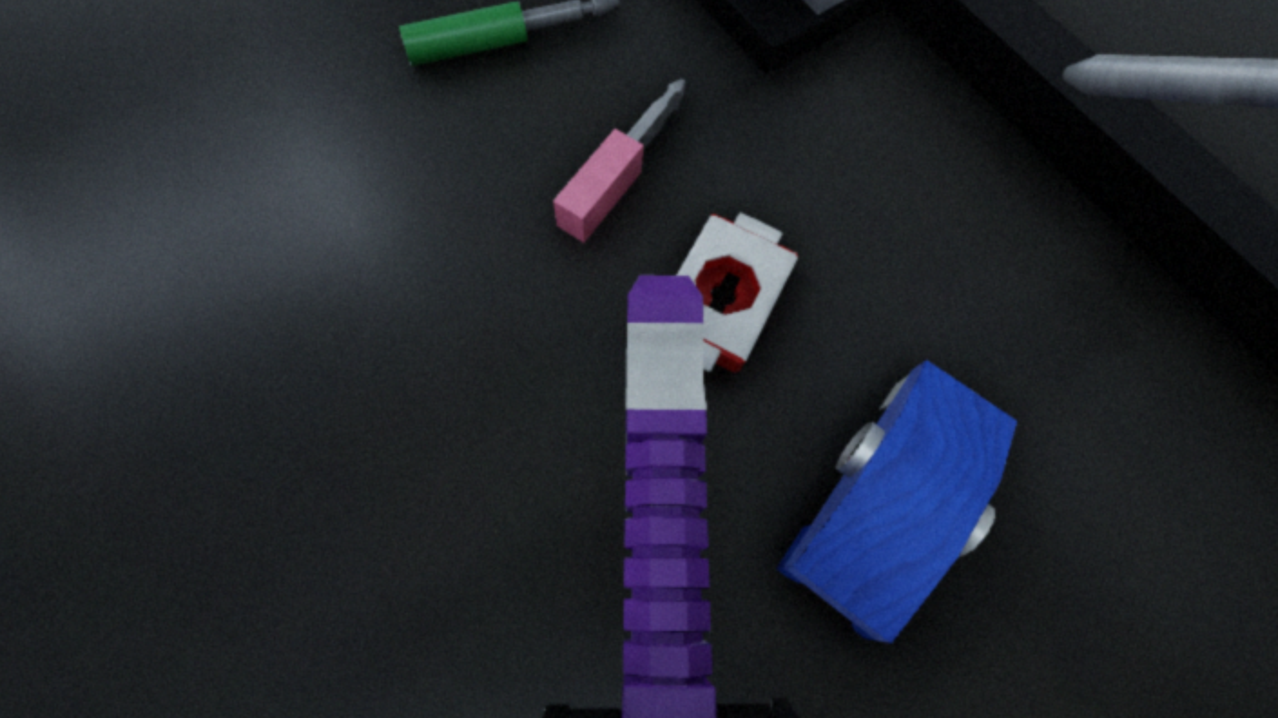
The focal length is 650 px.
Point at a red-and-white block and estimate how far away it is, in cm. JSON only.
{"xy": [751, 258], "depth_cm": 21.3}
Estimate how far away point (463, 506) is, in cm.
19.5
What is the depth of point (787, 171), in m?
0.240
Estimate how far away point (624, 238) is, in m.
0.228
